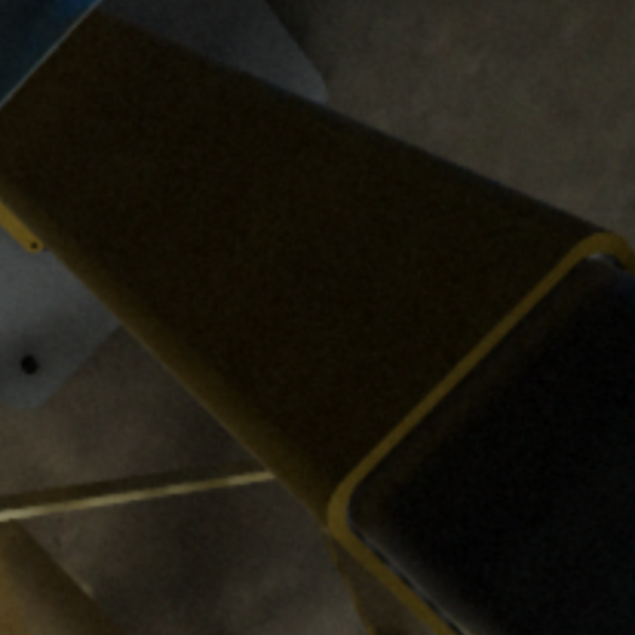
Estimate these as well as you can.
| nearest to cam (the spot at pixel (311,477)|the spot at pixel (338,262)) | The spot at pixel (311,477). |
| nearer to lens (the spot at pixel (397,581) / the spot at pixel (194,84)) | The spot at pixel (397,581). |
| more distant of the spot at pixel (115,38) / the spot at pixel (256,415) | The spot at pixel (115,38). |
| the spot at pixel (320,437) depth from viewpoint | 498 mm. |
